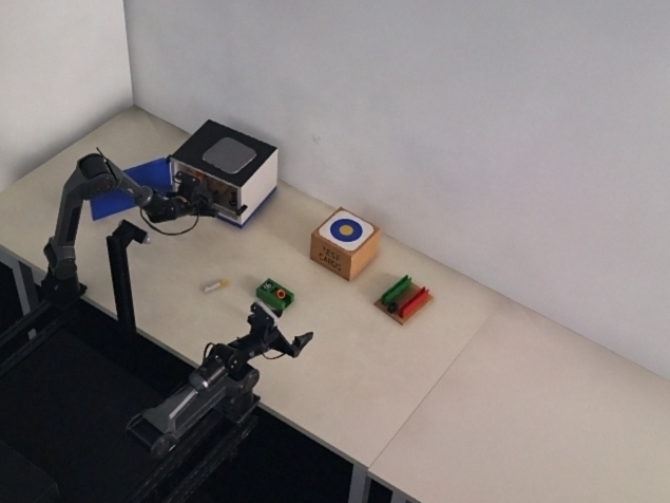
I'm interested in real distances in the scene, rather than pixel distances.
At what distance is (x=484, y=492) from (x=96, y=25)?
5.697 ft

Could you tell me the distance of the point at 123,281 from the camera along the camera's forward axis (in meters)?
2.417

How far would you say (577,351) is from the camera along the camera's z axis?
2.793 m

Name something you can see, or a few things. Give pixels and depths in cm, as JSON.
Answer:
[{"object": "rack", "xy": [405, 292], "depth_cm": 288.5}, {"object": "card box", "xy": [325, 253], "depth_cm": 289.8}, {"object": "green block", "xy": [270, 291], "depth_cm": 282.5}, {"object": "grey rounded-square plate", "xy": [234, 157], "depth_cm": 297.3}]

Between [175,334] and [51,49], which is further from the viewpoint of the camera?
[51,49]

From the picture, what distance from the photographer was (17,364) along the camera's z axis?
2.655 m

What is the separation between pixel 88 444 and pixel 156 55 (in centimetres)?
125.4

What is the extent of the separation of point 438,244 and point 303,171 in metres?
0.470

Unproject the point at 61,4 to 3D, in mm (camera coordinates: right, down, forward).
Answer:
(-765, -689, 2898)

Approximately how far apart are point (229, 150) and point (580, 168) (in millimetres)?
1032

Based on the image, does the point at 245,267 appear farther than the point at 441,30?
Yes

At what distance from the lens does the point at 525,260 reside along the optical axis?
2.781 m

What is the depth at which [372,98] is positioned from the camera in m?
2.748

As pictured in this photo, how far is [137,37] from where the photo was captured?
3.161 m

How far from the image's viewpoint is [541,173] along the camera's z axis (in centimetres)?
257.0

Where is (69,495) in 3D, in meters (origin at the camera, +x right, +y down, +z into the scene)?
(-0.623, 0.569, 2.406)

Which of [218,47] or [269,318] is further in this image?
[218,47]

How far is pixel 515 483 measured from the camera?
2.499 m
